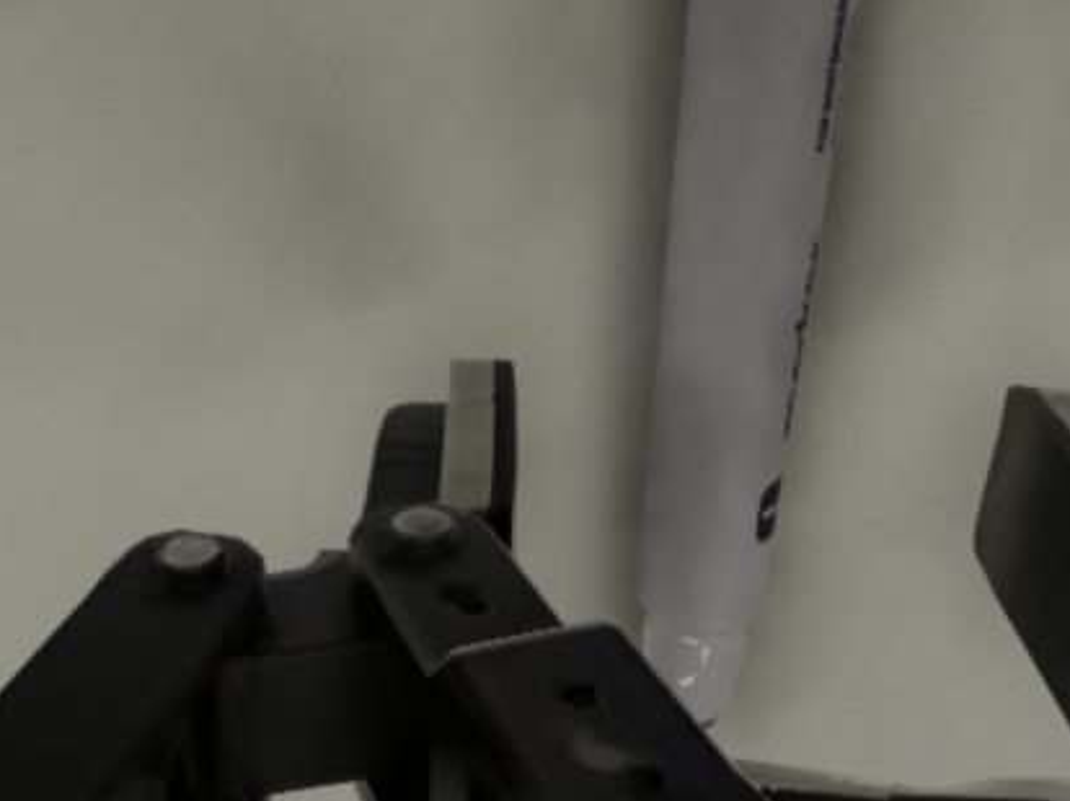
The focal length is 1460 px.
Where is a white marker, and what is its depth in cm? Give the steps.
Pixel: (740, 404)
Opposite edges: (661, 325), (803, 343)
Size in pixels = sqrt((803 - 661)**2 + (343 - 325)**2) = 143 px
True size ~ 1.6 cm
Distance from the camera = focal length * true size / size in pixels = 1460 * 1.6 / 143 = 16.3 cm
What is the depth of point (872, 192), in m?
0.175
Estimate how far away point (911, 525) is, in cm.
19.5
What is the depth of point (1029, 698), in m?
0.206
